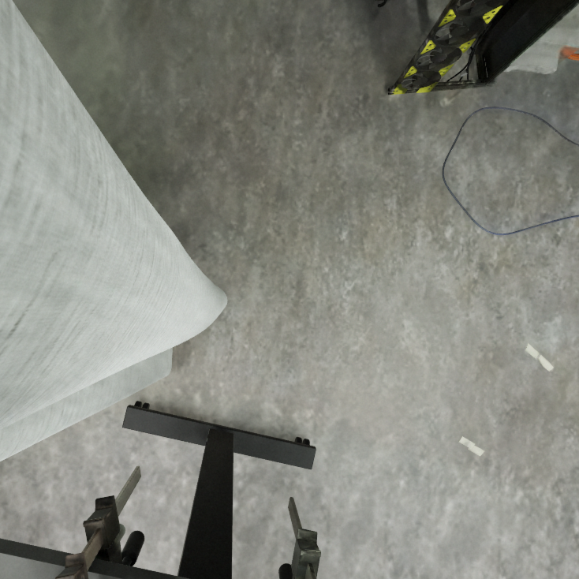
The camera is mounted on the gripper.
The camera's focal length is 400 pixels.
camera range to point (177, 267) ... 258mm.
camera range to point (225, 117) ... 1374mm.
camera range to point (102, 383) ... 503mm.
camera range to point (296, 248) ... 1395mm.
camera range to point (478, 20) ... 1143mm.
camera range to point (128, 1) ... 1338mm.
